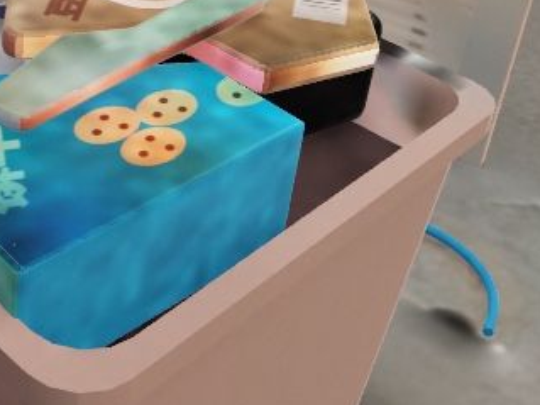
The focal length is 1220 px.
| estimated depth of the spot at (215,190) (centimeters) | 53.4 |
| more remote of the green utensil at (24,92) and the spot at (410,121) | spot at (410,121) |
| the spot at (85,7) distance to camera (centimeters) | 59.3 |
| dist the spot at (215,190) to the green utensil at (24,92) (centimeters) | 9.4 |
| extra depth of the spot at (315,161) over the spot at (97,183) (centimeters) | 17.1 |
| estimated 3D distance, the spot at (410,121) to the spot at (214,107) (centimeters) | 16.9 |
| the spot at (137,116) camera range (centimeters) | 55.2 |
| depth to the spot at (214,107) (centimeters) | 56.8 |
